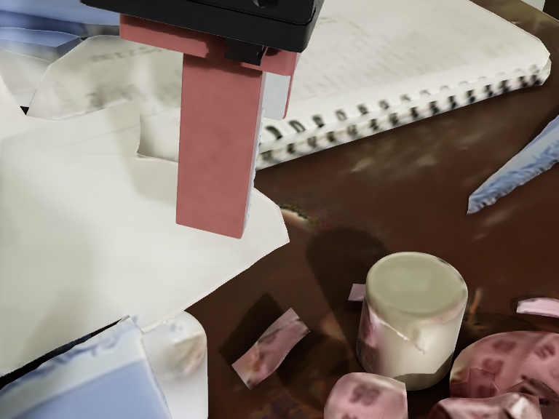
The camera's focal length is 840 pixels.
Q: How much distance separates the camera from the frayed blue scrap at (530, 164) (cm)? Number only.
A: 42.9
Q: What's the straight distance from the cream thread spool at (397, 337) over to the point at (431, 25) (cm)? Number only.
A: 26.9
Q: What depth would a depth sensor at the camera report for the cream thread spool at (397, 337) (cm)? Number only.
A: 29.6
